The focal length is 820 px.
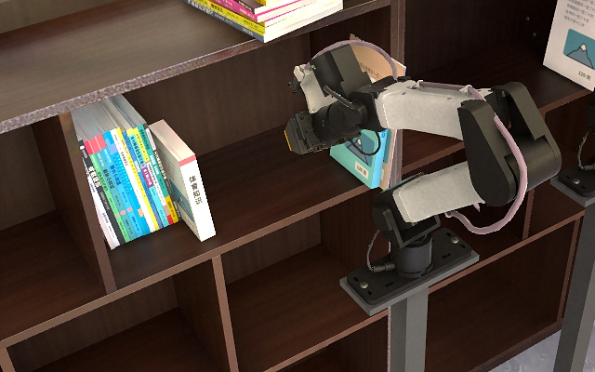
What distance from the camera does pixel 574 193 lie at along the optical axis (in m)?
1.397

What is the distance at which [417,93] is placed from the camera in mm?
1067

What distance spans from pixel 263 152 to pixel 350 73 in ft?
1.847

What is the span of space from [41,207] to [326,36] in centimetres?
65.6

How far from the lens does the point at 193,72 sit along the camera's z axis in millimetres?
1617

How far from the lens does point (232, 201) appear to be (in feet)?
5.239

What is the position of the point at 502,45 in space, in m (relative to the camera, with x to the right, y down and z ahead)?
(0.510, -0.350, 2.043)

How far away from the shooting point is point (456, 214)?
1108mm

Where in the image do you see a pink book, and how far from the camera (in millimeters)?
(263, 15), 1273 millimeters

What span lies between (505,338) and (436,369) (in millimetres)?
230

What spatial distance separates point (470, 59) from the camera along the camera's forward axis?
6.542 feet

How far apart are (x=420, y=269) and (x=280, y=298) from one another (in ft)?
2.366

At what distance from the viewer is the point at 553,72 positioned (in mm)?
1925

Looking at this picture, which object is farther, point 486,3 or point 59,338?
point 486,3

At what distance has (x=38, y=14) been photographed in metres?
1.397

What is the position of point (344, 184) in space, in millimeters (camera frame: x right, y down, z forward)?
(93, -3, 1619)

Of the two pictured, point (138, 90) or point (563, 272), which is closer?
point (138, 90)

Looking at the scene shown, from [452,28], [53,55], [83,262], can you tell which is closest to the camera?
[53,55]

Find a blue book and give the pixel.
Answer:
(139, 175)
